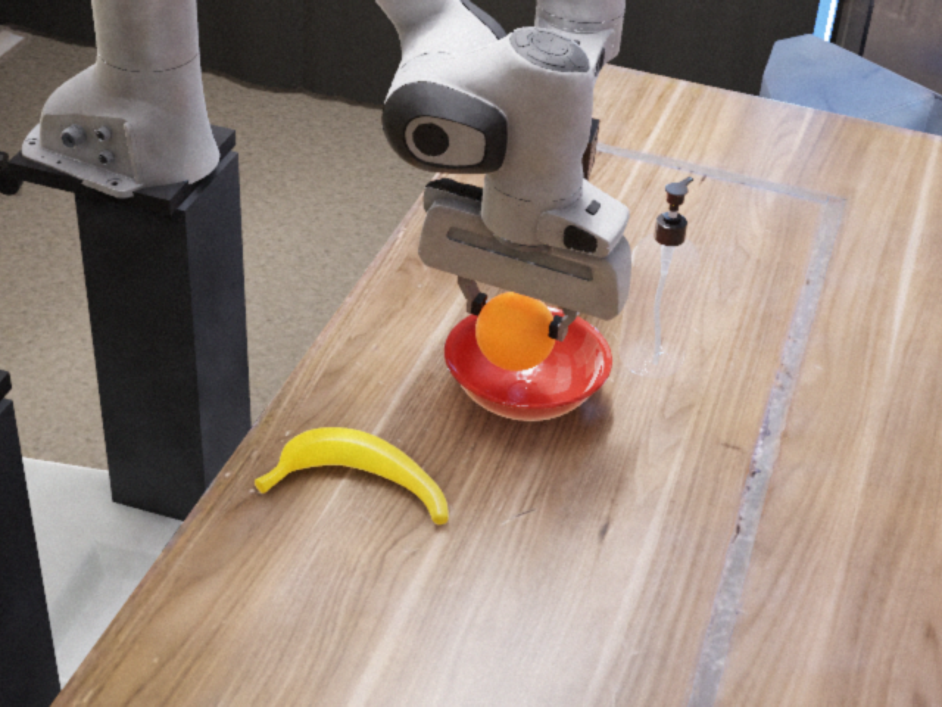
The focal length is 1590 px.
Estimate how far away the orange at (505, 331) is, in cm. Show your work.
Physical size ≈ 7.0 cm
Opposite edges: (475, 331), (548, 331)
Apparent size = 548 − 475 = 73 px
Distance = focal length × physical size ÷ apparent size = 1590 × 7.0 ÷ 73 = 152.5 cm
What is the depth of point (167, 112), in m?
1.757
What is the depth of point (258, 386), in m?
2.890
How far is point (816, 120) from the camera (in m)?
2.067
